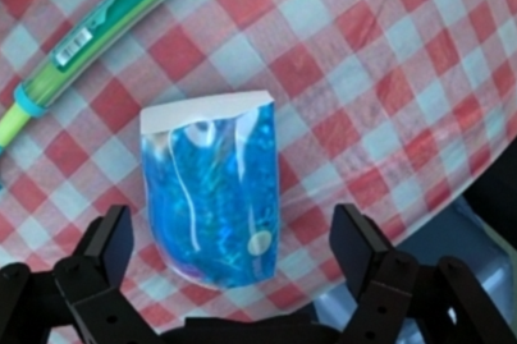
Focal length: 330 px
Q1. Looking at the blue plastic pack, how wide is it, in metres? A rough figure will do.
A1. 0.09 m

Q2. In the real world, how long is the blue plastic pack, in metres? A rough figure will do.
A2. 0.14 m

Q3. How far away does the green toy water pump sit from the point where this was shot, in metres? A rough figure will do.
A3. 0.19 m

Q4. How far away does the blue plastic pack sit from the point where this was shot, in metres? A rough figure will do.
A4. 0.18 m

